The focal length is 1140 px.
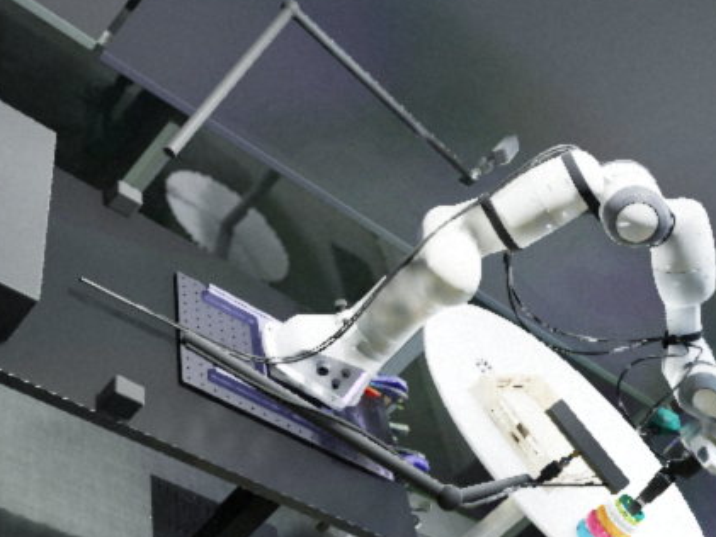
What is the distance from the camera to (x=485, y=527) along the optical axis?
8.637ft

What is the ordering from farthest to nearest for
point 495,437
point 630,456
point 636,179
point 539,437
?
point 630,456 > point 539,437 > point 495,437 > point 636,179

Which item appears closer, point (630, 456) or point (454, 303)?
point (454, 303)

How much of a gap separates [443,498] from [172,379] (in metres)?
0.53

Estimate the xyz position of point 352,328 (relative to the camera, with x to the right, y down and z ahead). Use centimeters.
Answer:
(-0.9, 10.7, 203.5)

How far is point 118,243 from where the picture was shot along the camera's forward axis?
6.785 ft

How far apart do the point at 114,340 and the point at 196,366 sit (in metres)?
0.15

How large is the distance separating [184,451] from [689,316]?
3.158ft

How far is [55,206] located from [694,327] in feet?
3.84

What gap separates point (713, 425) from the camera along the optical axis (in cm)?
205.8

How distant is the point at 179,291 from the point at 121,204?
205 millimetres

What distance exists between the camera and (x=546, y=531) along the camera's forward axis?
2129 mm

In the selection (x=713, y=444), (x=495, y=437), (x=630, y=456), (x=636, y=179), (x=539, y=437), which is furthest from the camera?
(x=630, y=456)

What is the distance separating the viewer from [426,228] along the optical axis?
6.601 ft

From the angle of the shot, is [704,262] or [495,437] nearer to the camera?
[704,262]

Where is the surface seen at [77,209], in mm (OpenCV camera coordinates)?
(-487, -100, 2061)

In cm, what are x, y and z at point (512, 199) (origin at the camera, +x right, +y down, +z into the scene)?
(26.0, -11.7, 191.8)

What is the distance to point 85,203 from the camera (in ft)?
6.88

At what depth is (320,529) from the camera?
7.132ft

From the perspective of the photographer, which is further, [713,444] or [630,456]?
[630,456]

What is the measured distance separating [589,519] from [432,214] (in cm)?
68.4

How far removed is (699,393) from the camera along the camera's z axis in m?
2.02

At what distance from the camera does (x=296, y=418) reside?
1.99 meters
